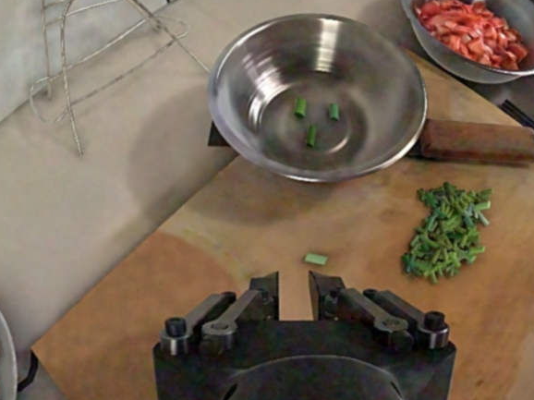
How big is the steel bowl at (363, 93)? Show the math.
True span ≈ 16.5 cm
Edges: (206, 97), (427, 97)
Span in the image = 427 − 206 = 221 px
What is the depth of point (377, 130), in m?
0.35
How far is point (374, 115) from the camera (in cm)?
35.7
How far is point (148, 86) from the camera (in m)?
0.43
